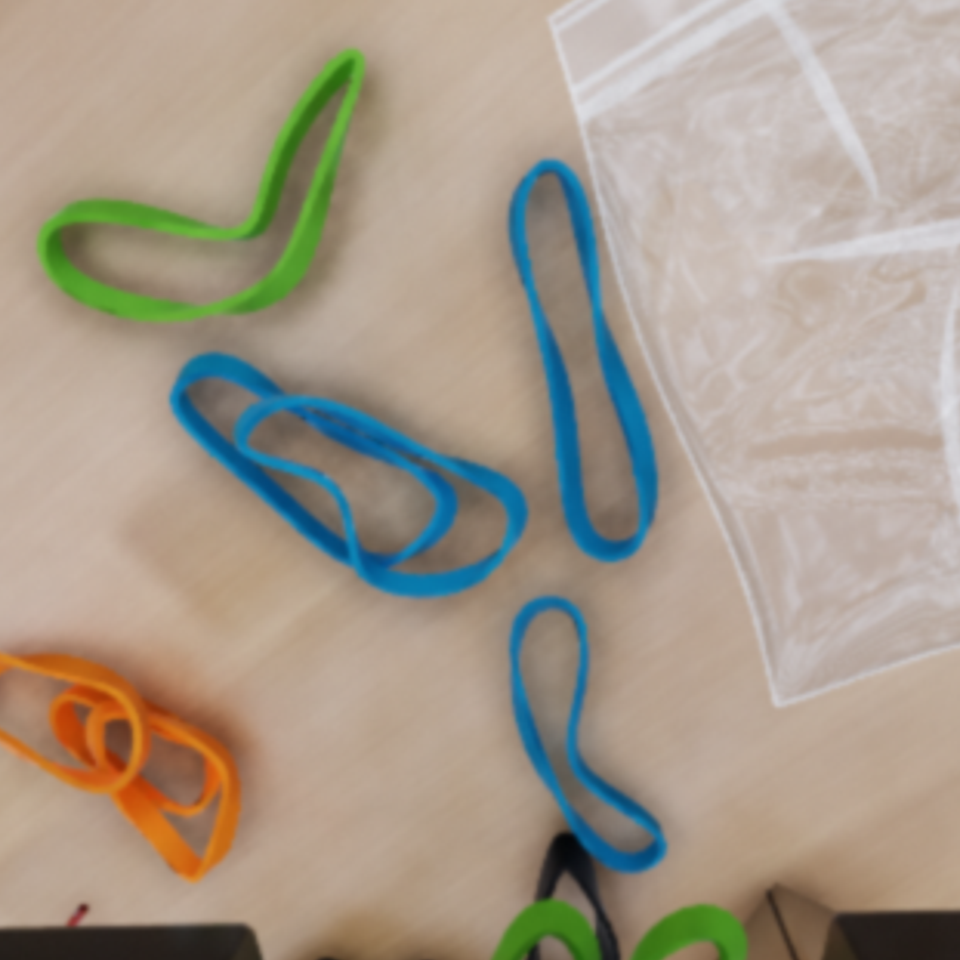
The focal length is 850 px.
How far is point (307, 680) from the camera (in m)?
0.201
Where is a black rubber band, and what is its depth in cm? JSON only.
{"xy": [575, 865], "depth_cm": 20.8}
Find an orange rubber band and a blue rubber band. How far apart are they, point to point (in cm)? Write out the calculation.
Orange rubber band: pixel (131, 702), depth ≈ 18.7 cm
Blue rubber band: pixel (529, 739), depth ≈ 20.3 cm
Difference in the image plane ≈ 8.8 cm
Depth difference = 20.3 − 18.7 = 1.6 cm
Total distance = √(difference in the image plane² + depth difference²) = √(8.8² + 1.6²) = 8.9 cm
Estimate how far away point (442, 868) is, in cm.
22.0
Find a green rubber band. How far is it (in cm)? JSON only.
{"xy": [692, 921], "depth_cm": 12.9}
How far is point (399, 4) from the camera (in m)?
0.157
